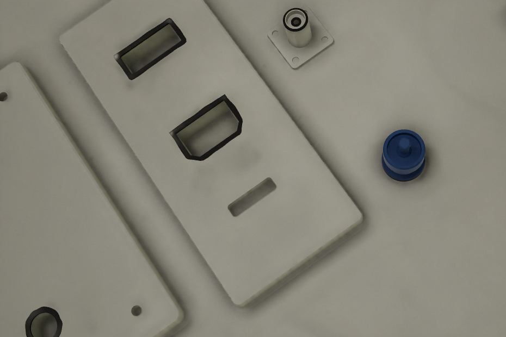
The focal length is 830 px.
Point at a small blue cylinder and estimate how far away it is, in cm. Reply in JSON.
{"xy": [407, 154], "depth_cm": 26.1}
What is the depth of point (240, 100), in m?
0.278
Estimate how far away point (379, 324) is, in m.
0.263
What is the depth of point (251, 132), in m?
0.275
